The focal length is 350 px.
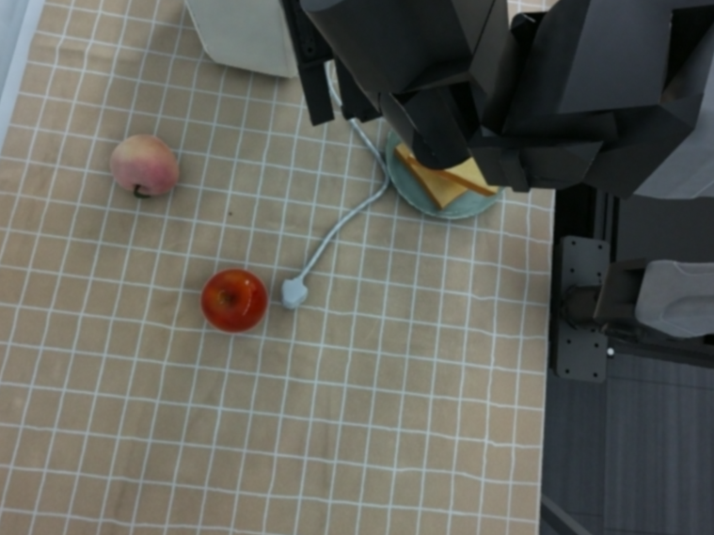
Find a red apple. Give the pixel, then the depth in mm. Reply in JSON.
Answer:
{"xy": [230, 309], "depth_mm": 404}

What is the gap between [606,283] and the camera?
1.319 ft

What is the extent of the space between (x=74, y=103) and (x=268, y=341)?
430 mm

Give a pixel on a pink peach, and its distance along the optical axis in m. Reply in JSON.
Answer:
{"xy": [150, 163], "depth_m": 0.427}

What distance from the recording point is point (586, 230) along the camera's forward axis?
0.592 metres

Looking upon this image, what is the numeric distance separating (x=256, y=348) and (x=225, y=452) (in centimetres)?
13.4

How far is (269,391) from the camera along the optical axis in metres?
0.464

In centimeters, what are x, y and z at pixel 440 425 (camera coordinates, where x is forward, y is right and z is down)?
(47.5, 11.2, 21.1)

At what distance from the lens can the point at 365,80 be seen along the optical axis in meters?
0.173

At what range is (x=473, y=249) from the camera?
1.674 ft

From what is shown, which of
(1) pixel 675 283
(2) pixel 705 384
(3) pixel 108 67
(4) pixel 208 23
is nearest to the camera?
(1) pixel 675 283

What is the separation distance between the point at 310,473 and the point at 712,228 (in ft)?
2.398

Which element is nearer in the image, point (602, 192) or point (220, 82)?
point (220, 82)

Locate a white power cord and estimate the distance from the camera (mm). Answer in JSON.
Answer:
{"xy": [293, 294], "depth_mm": 444}

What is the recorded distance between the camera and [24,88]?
0.491 metres

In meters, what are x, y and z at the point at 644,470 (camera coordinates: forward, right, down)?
(1.235, 0.998, 0.705)

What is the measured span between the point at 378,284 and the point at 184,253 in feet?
0.873

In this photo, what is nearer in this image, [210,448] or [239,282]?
[239,282]

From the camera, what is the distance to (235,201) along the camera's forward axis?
0.493 metres

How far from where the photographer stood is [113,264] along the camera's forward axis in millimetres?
470
